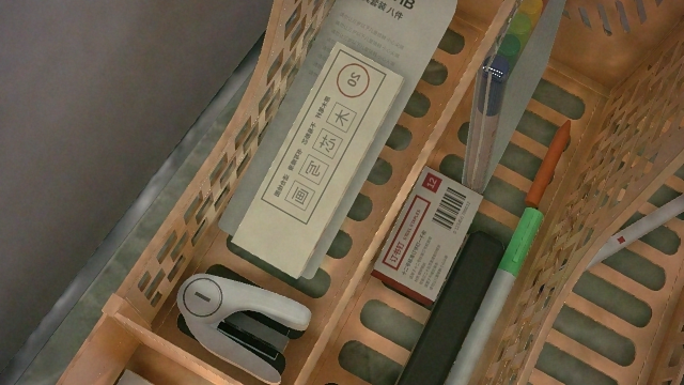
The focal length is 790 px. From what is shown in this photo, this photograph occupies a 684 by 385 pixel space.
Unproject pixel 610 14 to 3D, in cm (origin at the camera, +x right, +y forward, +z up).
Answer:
(14.2, 41.5, 9.4)

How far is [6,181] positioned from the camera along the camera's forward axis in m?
0.336

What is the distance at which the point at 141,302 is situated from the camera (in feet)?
1.166

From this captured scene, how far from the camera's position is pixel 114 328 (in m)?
0.336

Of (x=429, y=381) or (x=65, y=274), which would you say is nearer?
(x=429, y=381)

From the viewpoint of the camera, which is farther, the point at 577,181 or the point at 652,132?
the point at 577,181

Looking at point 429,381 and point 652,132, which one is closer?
point 652,132

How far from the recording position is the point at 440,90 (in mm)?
461

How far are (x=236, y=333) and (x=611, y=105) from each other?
24.8cm

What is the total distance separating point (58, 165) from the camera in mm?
371

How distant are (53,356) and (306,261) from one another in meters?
0.134

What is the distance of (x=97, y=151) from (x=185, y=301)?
91 mm

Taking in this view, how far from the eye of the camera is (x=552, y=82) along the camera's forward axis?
472mm

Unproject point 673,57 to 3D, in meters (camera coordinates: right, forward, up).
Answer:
(0.157, 0.373, 0.064)

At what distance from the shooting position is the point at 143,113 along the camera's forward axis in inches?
16.80

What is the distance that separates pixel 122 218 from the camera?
429mm

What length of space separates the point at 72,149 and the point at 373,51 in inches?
6.23
